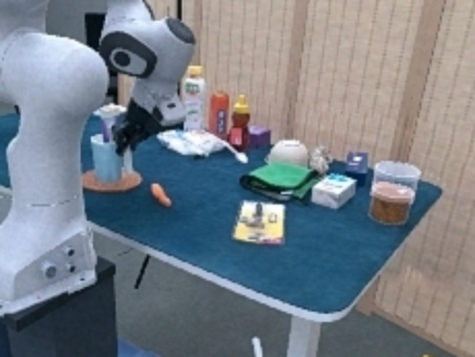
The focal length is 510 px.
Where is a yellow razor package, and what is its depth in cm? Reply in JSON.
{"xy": [252, 219], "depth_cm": 105.8}
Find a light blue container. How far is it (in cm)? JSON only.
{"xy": [106, 168], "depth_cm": 122.9}
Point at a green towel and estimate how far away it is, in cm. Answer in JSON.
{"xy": [275, 178], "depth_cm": 125.1}
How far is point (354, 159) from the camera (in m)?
1.354
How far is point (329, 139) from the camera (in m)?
2.034
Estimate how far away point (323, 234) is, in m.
1.052
